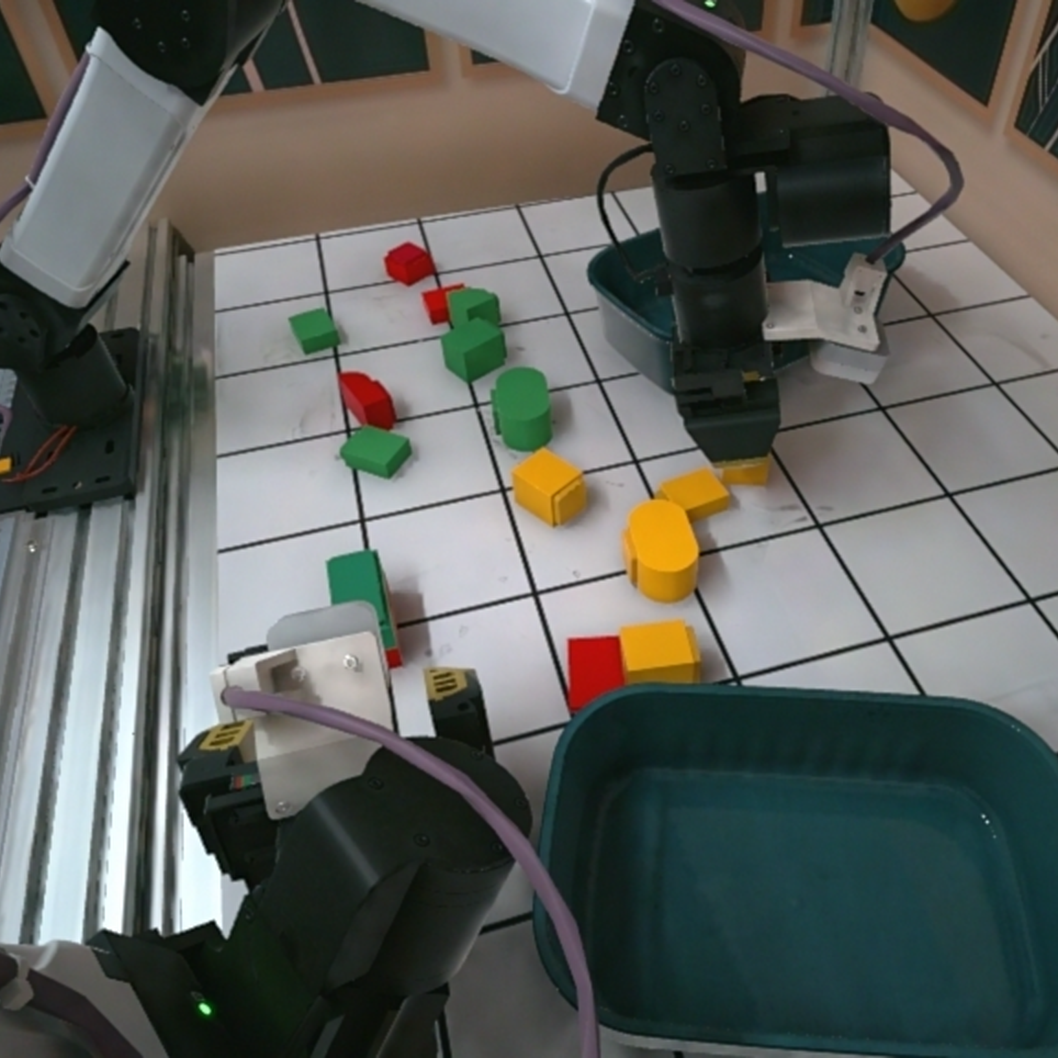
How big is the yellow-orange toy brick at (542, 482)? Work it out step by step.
Actual span: about 5.3 cm
Opposite edges: (518, 466), (581, 509)
Apparent span = sqrt((581 - 518)^2 + (509 - 466)^2) = 76 px
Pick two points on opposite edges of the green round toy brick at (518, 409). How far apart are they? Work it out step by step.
Actual span: about 4.4 cm
Opposite edges: (492, 412), (550, 407)
Apparent span = sqrt((550 - 492)^2 + (412 - 407)^2) = 58 px
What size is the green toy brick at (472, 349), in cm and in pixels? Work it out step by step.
Actual span: about 5.6 cm
Opposite edges: (444, 364), (505, 334)
Apparent span = sqrt((505 - 444)^2 + (364 - 334)^2) = 68 px
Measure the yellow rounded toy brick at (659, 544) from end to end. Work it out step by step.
Actual span: about 6.9 cm
Opposite edges: (659, 499), (659, 602)
Apparent span = 602 - 499 = 103 px
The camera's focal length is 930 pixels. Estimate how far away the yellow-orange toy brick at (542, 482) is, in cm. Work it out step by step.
Distance = focal length * actual span / apparent span = 930 * 5.3 / 76 = 64.9 cm
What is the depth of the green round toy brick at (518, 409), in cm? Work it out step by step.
Distance = focal length * actual span / apparent span = 930 * 4.4 / 58 = 70.6 cm
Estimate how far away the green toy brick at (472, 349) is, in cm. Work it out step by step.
Distance = focal length * actual span / apparent span = 930 * 5.6 / 68 = 76.6 cm
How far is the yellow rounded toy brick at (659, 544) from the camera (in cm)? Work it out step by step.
Distance = focal length * actual span / apparent span = 930 * 6.9 / 103 = 62.3 cm
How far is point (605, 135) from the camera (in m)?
1.018
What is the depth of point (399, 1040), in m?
0.304
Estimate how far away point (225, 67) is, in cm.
47.0
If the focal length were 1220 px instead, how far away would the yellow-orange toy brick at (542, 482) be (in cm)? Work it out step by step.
Distance = focal length * actual span / apparent span = 1220 * 5.3 / 76 = 85.1 cm
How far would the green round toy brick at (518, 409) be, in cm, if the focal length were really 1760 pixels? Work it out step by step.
Distance = focal length * actual span / apparent span = 1760 * 4.4 / 58 = 133.5 cm
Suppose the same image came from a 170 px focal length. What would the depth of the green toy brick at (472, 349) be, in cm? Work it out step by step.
Distance = focal length * actual span / apparent span = 170 * 5.6 / 68 = 14.0 cm
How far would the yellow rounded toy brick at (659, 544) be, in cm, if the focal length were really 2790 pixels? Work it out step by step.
Distance = focal length * actual span / apparent span = 2790 * 6.9 / 103 = 186.9 cm
